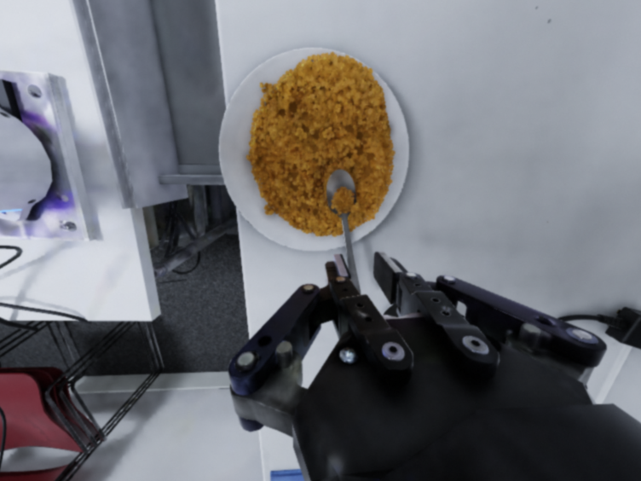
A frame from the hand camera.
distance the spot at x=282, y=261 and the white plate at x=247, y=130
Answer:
14.6cm
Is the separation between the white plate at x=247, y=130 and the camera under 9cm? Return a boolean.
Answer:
false
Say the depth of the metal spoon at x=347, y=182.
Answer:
22.7cm
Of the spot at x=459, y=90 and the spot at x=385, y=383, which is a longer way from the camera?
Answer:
the spot at x=459, y=90
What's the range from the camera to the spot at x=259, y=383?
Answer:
7.1cm
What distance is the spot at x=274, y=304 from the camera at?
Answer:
28.4cm
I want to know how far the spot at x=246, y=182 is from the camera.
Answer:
22.7cm
